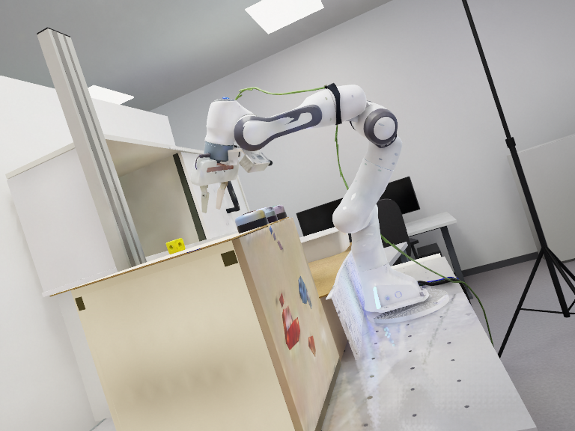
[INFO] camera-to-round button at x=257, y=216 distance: 0.89 m
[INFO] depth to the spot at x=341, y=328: 1.25 m
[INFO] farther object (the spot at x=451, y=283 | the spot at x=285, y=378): the spot at x=451, y=283
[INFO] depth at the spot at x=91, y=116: 1.15 m
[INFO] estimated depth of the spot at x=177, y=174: 1.67 m
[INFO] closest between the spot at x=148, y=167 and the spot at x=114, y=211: the spot at x=114, y=211
